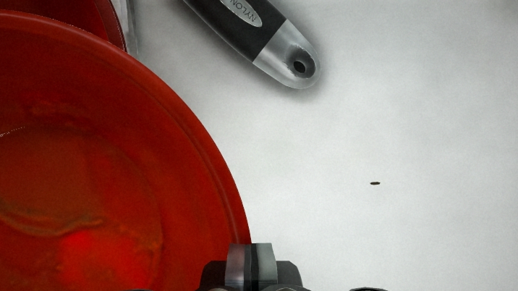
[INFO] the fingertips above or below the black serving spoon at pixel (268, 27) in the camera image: Below
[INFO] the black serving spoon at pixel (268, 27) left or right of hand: Right
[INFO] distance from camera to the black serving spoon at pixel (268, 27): 284 mm
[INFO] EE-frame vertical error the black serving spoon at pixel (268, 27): 87 mm up
